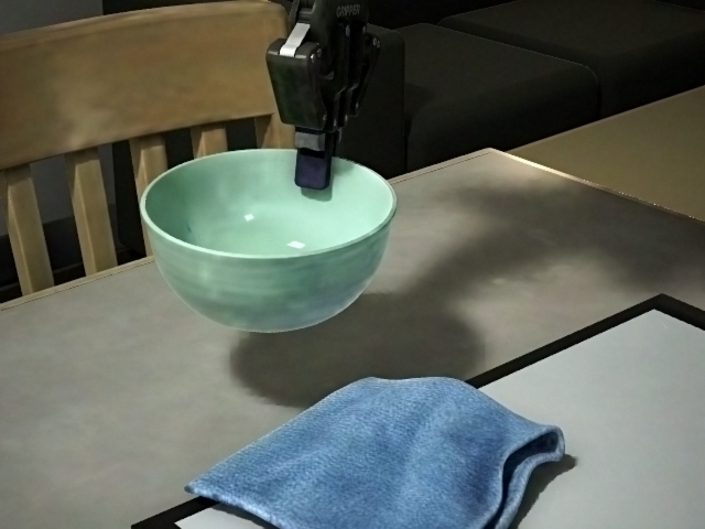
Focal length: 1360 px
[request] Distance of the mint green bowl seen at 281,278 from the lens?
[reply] Its depth is about 74.6 centimetres.
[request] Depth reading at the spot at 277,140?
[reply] Looks like 123.1 centimetres.
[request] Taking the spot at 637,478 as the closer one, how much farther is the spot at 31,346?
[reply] About 16.3 centimetres further away.
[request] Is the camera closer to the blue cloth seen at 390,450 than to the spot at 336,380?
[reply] yes
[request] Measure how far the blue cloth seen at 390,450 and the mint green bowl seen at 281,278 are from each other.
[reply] I get 11.1 centimetres.
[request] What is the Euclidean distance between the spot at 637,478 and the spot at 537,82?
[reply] The distance is about 190.1 centimetres.
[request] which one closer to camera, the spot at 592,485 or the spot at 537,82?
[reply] The spot at 592,485 sits closer.
